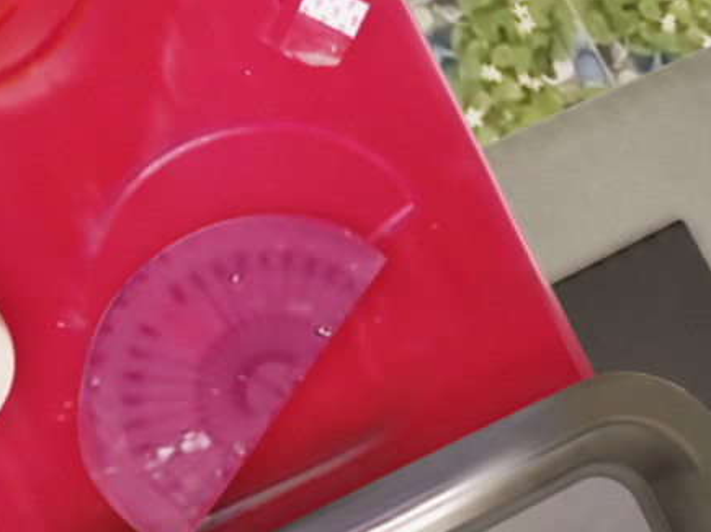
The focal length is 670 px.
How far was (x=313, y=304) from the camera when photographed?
19.7 cm

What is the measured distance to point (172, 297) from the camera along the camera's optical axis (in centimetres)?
19.2

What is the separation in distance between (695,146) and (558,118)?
126mm

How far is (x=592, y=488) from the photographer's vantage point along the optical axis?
19.7 cm

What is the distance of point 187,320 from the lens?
192 millimetres

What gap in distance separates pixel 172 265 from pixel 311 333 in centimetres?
4.4

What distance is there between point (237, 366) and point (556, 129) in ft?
1.53

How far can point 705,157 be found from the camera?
589 millimetres

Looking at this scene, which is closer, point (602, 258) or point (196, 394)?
point (196, 394)

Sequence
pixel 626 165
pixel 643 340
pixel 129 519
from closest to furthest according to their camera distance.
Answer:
pixel 129 519 → pixel 643 340 → pixel 626 165

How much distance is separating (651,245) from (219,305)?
46.7 centimetres

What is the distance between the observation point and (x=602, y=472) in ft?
0.65

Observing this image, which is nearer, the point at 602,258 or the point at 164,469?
the point at 164,469

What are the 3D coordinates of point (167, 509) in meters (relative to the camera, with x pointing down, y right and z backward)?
(0.066, -0.050, -0.182)

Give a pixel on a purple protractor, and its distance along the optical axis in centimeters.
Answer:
(241,304), 19.4 centimeters

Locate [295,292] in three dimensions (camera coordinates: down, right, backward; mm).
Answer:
(8, -18, -197)

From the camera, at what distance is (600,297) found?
0.55 meters

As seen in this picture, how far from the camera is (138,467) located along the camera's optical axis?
7.21 inches
